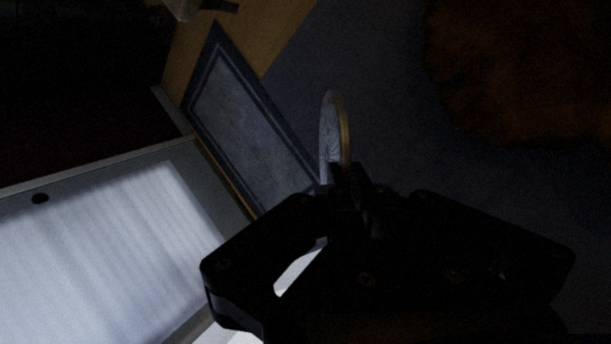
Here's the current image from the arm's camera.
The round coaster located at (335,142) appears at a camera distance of 17.0 centimetres.
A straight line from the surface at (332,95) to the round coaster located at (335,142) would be 3.6 centimetres long.
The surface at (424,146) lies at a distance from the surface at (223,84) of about 145.3 centimetres.
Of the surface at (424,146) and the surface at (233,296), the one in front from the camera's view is the surface at (233,296).
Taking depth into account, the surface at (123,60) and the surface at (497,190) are 192.7 centimetres apart.
